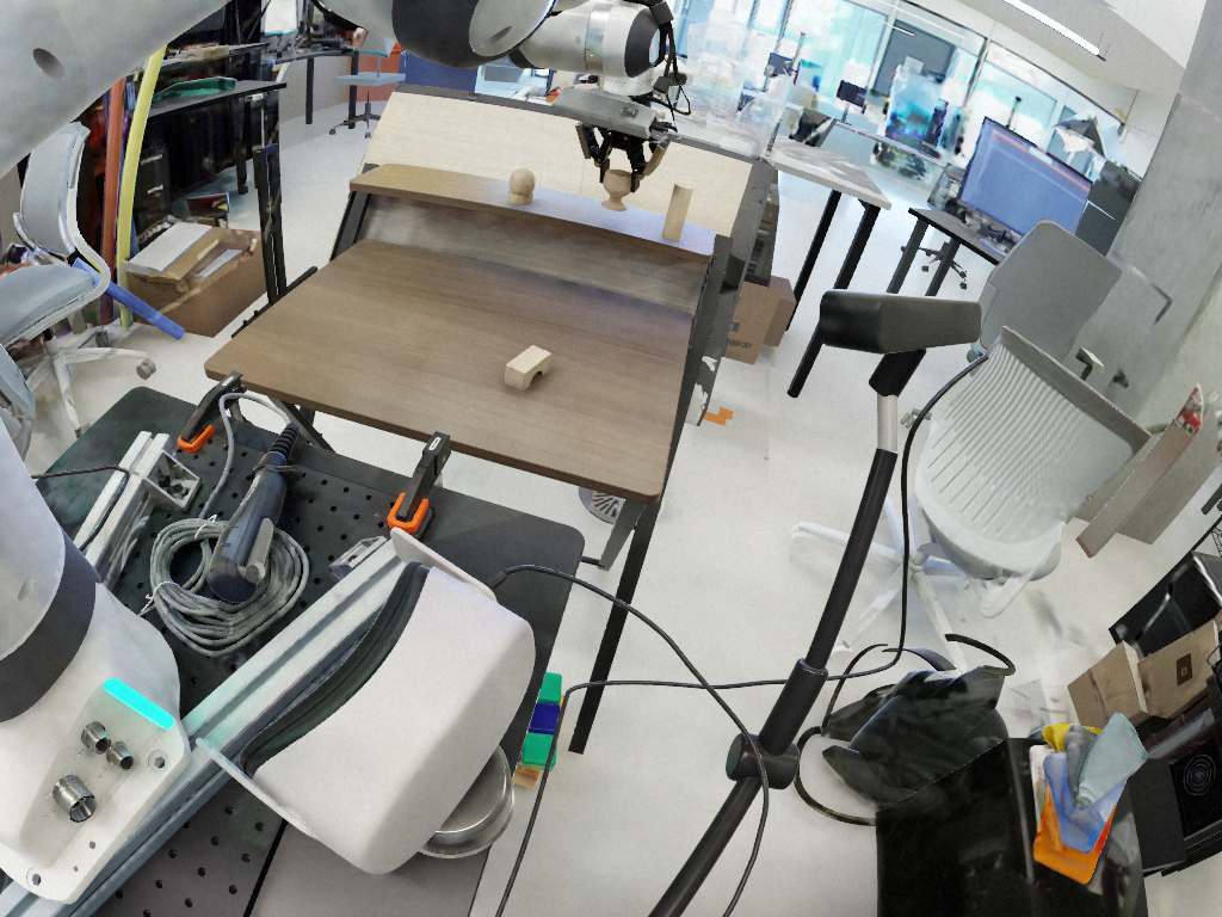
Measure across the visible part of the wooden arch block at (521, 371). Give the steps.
Actual size ≈ 7.0 cm
Edge pixels: (506, 384), (547, 351)
Size in pixels = √((547 − 506)² + (384 − 351)²) = 53 px
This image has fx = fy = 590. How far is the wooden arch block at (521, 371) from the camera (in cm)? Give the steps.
Distance = focal length × actual size ÷ size in pixels = 590 × 7.0 ÷ 53 = 77.9 cm
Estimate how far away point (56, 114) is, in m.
0.118
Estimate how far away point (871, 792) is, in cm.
99.9
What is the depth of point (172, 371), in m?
1.603
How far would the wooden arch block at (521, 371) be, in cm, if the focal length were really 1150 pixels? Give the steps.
Distance = focal length × actual size ÷ size in pixels = 1150 × 7.0 ÷ 53 = 151.9 cm
